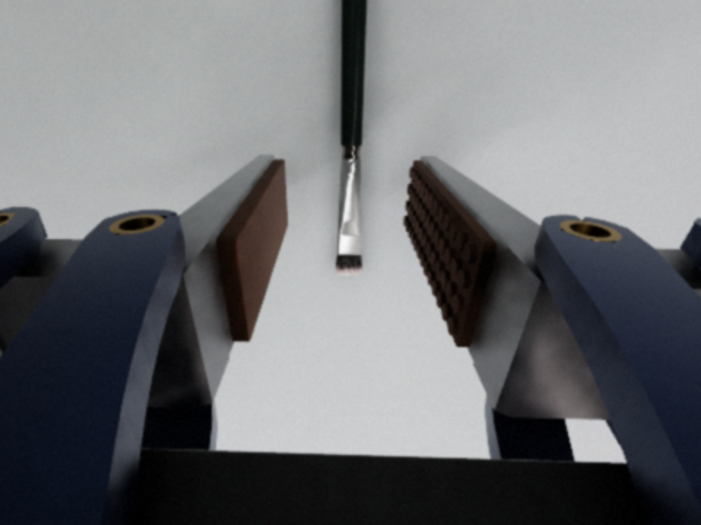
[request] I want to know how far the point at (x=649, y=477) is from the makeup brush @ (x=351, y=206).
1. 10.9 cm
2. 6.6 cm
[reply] 1
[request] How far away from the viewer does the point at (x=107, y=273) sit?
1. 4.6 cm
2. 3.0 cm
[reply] 2
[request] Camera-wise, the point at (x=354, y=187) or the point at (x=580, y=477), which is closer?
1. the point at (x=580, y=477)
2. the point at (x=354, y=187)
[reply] 1
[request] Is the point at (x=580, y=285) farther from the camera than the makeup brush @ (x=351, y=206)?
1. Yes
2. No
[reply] 2
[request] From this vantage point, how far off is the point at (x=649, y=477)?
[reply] 1.9 cm
